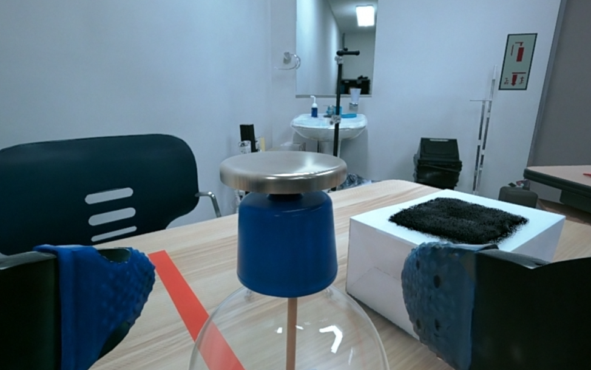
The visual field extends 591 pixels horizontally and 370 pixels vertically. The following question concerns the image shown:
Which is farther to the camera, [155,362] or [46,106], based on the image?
[46,106]

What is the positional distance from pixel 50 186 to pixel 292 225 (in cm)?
82.0

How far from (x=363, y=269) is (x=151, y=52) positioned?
1.281 metres

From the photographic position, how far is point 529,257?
6.6 centimetres

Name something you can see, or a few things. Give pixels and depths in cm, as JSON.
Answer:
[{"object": "black fur cloth", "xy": [472, 217], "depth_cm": 27.2}, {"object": "blue stopper", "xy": [276, 219], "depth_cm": 10.7}]

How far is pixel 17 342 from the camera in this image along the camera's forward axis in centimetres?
6.2

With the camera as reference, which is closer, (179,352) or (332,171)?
(332,171)

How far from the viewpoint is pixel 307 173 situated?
10.0cm

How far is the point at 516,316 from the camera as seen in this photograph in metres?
0.062

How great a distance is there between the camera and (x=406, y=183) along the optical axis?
2.268ft

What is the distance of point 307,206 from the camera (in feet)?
0.367

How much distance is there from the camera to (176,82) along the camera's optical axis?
1405 mm

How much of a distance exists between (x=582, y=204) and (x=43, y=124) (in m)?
1.302

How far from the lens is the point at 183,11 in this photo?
1414 mm

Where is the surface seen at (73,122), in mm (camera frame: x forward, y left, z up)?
(943, 657, 185)

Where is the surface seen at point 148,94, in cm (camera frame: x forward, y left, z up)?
(124.1, 57.1, 35.2)

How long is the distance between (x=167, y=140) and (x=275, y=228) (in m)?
0.863

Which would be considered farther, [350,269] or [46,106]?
[46,106]
